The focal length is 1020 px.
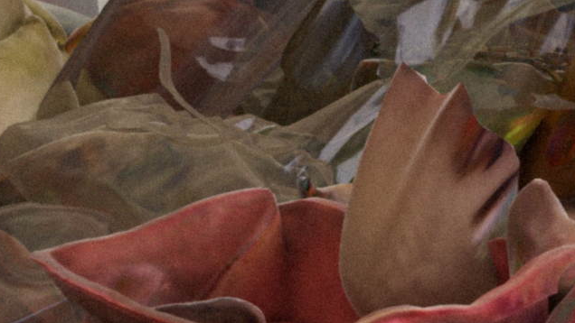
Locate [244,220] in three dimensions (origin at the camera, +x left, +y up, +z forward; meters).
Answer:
(0.029, -0.041, 0.706)

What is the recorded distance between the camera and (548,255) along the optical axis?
506 mm

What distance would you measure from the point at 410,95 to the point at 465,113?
0.06 meters

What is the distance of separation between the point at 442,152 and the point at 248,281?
20.5 centimetres

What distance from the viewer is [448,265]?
22.73 inches

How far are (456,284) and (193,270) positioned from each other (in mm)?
189

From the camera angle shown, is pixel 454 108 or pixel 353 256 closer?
pixel 454 108

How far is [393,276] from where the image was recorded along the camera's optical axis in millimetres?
582

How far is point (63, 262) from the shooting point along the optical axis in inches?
24.71

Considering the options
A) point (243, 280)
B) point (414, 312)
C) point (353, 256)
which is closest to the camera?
point (414, 312)

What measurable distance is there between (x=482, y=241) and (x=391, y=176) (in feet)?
0.22

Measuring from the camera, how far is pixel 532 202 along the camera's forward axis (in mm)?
559

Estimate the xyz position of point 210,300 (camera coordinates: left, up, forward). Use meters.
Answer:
(0.051, -0.092, 0.677)

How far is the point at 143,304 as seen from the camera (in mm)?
663

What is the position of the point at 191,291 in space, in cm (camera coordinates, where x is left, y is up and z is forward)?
(6.4, -8.7, 68.7)

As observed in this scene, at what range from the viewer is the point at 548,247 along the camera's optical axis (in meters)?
0.52

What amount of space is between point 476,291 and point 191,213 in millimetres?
204

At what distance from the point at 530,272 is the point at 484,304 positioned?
0.04 m

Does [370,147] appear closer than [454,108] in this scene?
No

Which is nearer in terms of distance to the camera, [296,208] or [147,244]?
[147,244]

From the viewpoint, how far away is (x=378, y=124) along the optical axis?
62.8cm

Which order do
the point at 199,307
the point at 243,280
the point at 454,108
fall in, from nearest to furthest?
the point at 454,108, the point at 199,307, the point at 243,280

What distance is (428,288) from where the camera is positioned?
581 mm
